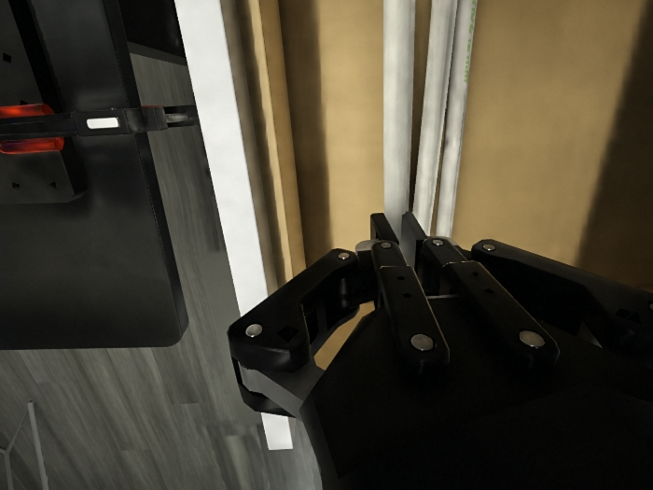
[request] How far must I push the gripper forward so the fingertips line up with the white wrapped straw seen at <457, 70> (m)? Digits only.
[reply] 0.088
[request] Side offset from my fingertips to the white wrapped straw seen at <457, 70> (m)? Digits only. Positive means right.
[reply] 0.060
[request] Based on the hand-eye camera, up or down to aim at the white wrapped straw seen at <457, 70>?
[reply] up
